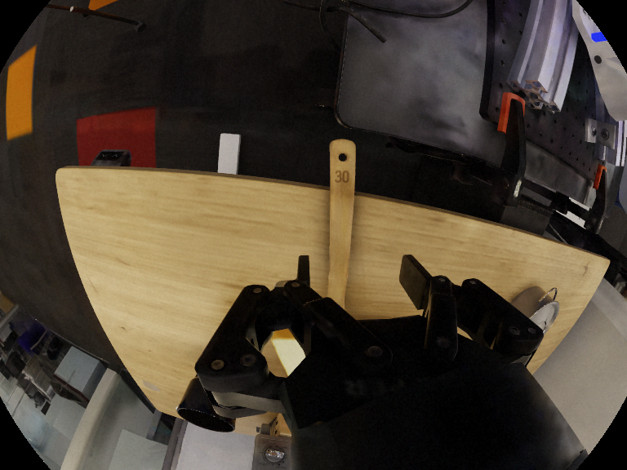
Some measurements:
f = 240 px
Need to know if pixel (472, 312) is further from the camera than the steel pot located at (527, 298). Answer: nope
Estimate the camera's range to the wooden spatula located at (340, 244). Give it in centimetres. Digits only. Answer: 23.6
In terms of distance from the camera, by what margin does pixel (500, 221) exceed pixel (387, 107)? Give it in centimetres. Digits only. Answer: 27.1
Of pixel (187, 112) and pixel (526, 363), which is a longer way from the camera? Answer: pixel (187, 112)
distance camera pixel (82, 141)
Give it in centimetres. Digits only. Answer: 78.5
